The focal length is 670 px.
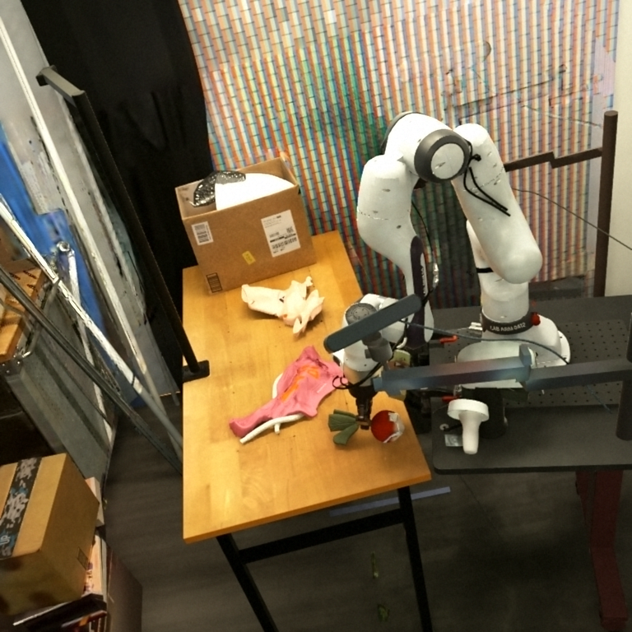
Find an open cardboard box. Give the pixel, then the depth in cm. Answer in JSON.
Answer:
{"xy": [230, 264], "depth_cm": 226.5}

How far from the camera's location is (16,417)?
7.729 feet

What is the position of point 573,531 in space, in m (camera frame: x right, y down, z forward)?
(0.897, 0.748, 2.326)

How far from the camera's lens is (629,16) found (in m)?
2.408

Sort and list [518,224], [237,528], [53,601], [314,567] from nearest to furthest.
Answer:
1. [518,224]
2. [237,528]
3. [53,601]
4. [314,567]

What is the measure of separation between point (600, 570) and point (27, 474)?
171.3 cm

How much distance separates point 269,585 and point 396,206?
1.623 meters

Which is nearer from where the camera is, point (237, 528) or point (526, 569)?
point (237, 528)

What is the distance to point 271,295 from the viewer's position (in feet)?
7.067

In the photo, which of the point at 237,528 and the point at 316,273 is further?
the point at 316,273

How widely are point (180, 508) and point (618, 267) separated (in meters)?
2.213

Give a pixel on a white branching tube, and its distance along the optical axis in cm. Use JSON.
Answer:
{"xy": [275, 422], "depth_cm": 174.7}

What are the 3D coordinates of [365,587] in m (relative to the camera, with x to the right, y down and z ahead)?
(0.172, 0.939, 2.318)

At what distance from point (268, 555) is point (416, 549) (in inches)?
16.21

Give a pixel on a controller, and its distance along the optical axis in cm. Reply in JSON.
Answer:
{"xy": [476, 407], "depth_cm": 146.9}

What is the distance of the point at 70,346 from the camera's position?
7.875 ft

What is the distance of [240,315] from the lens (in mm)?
2203

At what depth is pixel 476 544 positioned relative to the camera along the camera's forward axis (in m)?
2.361

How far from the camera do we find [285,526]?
258.2 cm

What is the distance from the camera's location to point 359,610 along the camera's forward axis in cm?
225.7

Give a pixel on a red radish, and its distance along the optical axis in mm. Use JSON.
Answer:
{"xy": [386, 427], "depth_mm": 1589}
